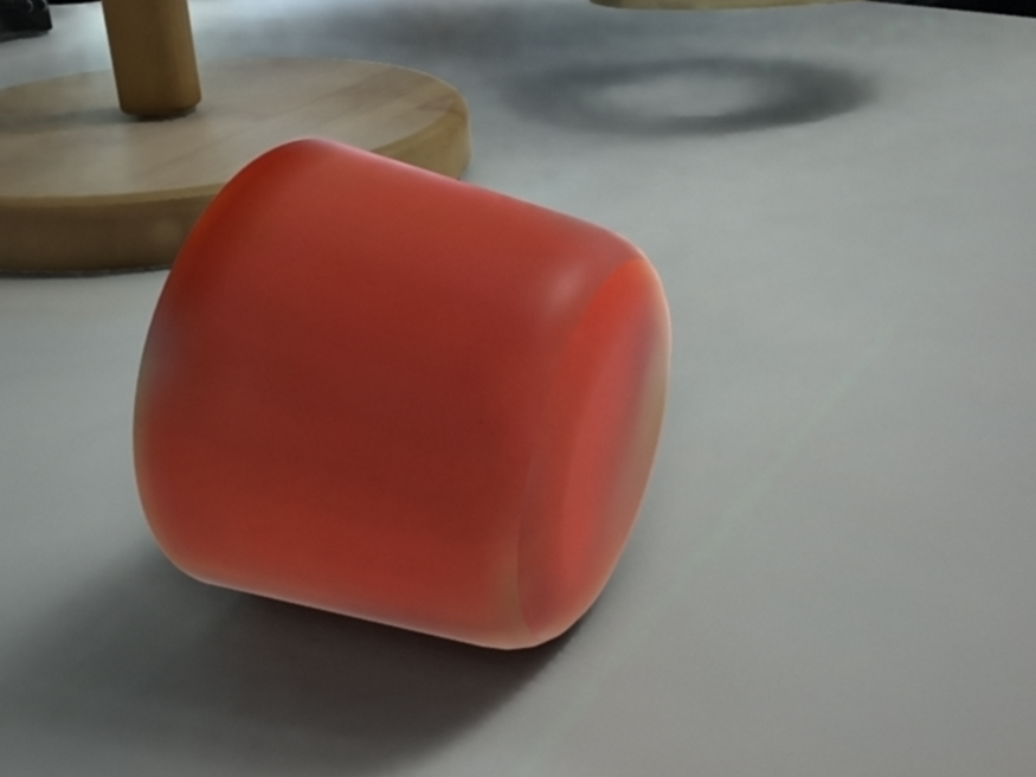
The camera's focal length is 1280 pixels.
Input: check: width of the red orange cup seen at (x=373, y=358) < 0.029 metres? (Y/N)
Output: N.
